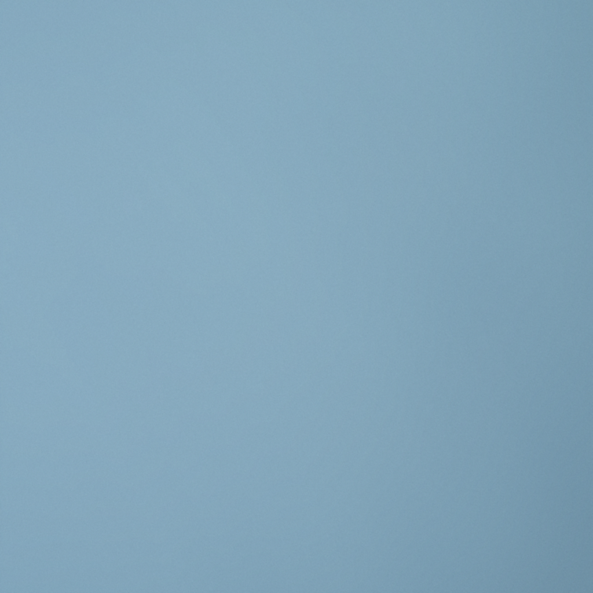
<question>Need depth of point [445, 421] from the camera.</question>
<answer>I'd estimate 443 mm.</answer>
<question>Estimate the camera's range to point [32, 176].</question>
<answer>354 mm.</answer>
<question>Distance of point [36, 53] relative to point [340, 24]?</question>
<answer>That's roughly 201 mm.</answer>
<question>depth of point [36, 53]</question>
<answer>I'd estimate 355 mm.</answer>
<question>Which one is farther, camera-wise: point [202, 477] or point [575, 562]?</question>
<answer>Point [575, 562], I'd say.</answer>
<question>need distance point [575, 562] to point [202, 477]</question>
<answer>I'd say 318 mm.</answer>
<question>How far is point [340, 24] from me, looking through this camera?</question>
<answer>Its depth is about 416 mm.</answer>
